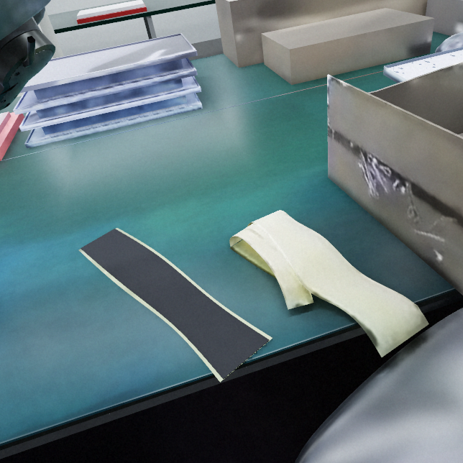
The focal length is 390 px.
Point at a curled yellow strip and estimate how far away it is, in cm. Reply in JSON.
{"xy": [271, 243], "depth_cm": 60.7}
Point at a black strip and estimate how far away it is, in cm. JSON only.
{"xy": [111, 253], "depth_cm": 70.4}
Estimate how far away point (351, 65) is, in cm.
133.5
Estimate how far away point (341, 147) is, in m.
0.722
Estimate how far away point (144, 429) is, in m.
1.197
